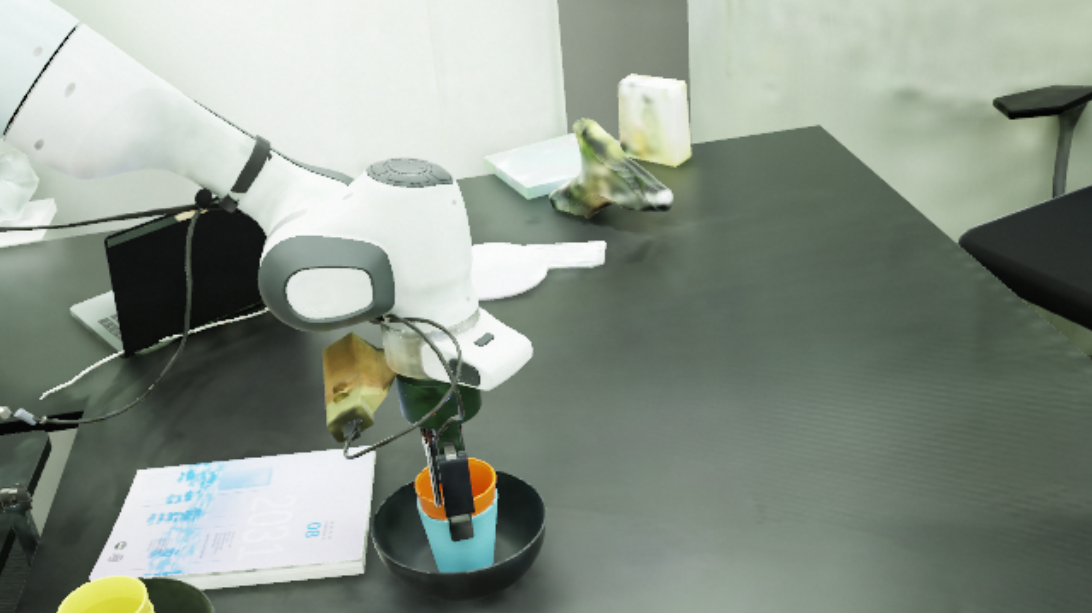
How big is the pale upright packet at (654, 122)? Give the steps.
Real size ≈ 14.3 cm
Endpoints: (654, 77), (654, 162)
Size in pixels = 162 − 77 = 85 px
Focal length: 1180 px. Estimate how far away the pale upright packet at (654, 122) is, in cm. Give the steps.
Depth = focal length × real size ÷ size in pixels = 1180 × 14.3 ÷ 85 = 198.5 cm
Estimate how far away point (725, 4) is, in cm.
268.6
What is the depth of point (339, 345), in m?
1.08
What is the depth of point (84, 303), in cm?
180.2
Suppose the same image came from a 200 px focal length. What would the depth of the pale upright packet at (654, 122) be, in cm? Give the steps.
Depth = focal length × real size ÷ size in pixels = 200 × 14.3 ÷ 85 = 33.6 cm
